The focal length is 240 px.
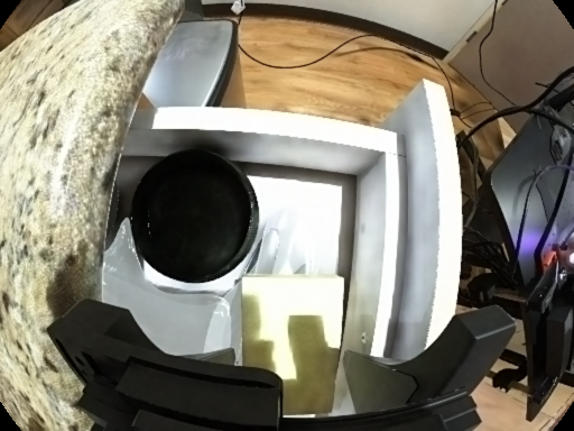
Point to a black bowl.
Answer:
(192, 216)

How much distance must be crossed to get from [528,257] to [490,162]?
132.3 cm

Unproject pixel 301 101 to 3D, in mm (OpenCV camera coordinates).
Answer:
(63, -514, 979)

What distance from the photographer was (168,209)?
0.168m

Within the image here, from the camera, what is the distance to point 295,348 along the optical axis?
141 millimetres

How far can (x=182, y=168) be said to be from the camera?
0.567ft

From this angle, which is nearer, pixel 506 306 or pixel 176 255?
pixel 176 255

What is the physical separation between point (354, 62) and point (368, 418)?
1365 millimetres

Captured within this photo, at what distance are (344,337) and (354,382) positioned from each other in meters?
0.059

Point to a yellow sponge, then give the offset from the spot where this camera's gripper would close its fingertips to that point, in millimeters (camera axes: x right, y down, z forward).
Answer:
[280,340], offset (-6, -11, 3)

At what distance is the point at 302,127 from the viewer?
0.436ft

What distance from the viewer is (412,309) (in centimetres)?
11.3

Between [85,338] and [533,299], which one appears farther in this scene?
[533,299]

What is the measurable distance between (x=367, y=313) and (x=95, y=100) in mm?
179

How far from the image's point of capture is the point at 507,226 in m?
0.186

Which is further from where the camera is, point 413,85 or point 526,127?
point 413,85

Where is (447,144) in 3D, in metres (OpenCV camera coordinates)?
(0.091, -0.040, 0.107)

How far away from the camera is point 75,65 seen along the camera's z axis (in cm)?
5.4

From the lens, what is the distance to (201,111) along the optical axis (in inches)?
5.10
